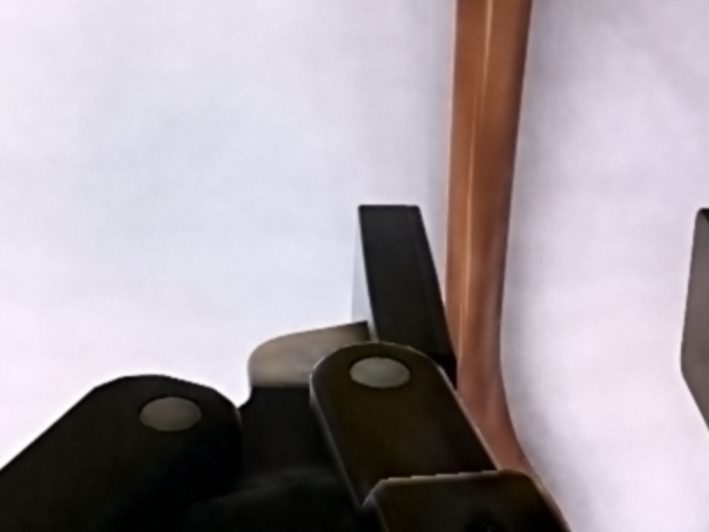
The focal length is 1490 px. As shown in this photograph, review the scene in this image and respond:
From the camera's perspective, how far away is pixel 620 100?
240 mm

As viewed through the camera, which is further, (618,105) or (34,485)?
(618,105)

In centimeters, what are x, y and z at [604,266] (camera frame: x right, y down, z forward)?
(4.2, 0.0, 25.3)

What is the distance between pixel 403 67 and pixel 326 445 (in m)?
0.124

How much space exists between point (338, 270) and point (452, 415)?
0.433 feet

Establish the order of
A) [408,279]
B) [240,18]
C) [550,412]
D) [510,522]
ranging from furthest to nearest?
1. [550,412]
2. [240,18]
3. [408,279]
4. [510,522]

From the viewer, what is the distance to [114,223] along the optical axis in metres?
0.247

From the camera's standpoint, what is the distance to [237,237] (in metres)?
0.248

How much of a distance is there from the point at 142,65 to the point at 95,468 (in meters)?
0.130

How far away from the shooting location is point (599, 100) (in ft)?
0.786

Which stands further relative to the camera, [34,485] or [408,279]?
[408,279]

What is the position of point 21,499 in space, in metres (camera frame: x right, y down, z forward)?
(-0.024, 0.017, 0.109)

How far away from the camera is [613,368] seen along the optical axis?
0.262 meters

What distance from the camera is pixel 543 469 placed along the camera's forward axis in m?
0.271

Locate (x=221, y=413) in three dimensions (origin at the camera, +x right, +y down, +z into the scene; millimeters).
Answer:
(-11, 12, 121)

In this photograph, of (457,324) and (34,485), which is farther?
(457,324)

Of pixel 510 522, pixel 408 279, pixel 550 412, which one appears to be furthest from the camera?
pixel 550 412

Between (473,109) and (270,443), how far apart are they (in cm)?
10.0

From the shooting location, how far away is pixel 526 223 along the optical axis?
0.249m

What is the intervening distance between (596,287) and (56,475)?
0.513 ft

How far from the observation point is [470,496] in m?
0.104

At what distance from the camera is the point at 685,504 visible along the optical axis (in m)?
0.276
